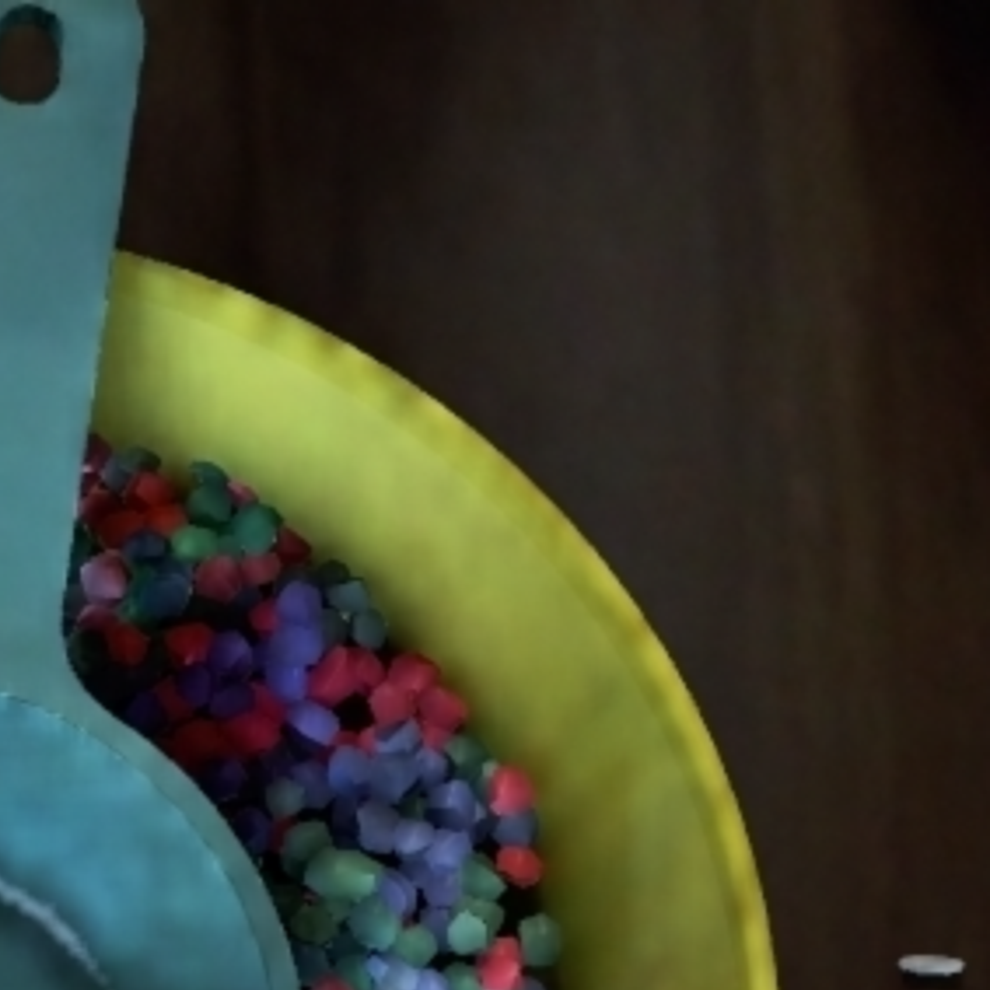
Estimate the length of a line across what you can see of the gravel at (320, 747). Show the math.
Actual size ≈ 2.9 cm
Endpoints: (228, 630), (410, 860)
Apparent size = sqrt((410 - 228)^2 + (860 - 630)^2) = 293 px
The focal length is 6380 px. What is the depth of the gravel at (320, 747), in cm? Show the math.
Distance = focal length * actual size / apparent size = 6380 * 2.9 / 293 = 63.1 cm
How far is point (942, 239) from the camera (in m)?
0.710
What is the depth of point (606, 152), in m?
0.715
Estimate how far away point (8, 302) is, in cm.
62.6
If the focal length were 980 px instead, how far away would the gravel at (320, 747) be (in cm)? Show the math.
Distance = focal length * actual size / apparent size = 980 * 2.9 / 293 = 9.7 cm
